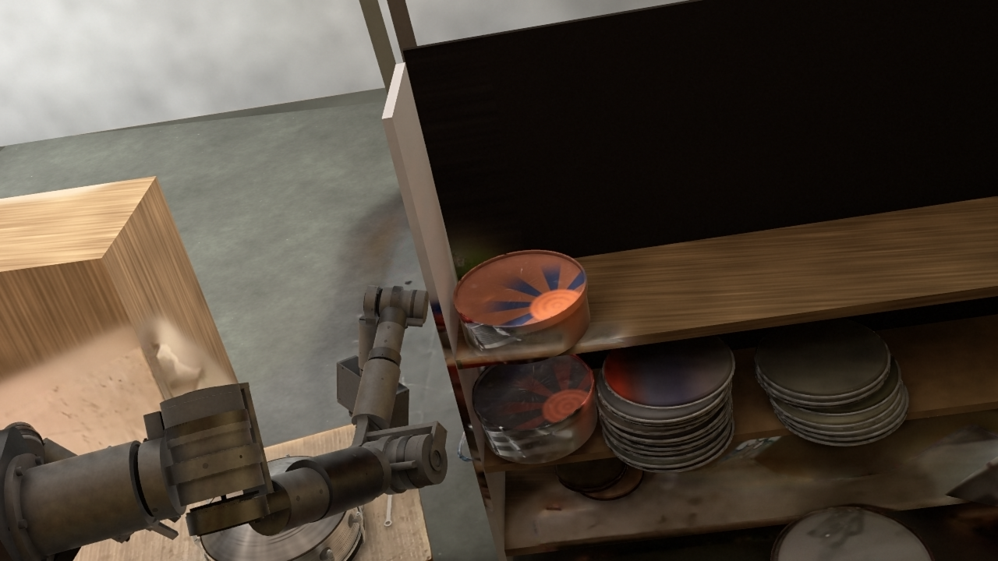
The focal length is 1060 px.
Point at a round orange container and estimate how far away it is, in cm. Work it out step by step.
Position in the image: (511, 292)
Opposite edges: (460, 320), (586, 294)
Size in pixels = √((586 - 460)² + (320 - 294)²) = 129 px
Real size ≈ 23.2 cm
Distance from the camera = focal length · real size / size in pixels = 1060 · 23.2 / 129 = 190.6 cm
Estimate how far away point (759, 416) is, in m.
2.056
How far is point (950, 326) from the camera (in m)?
2.178
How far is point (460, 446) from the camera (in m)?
2.074
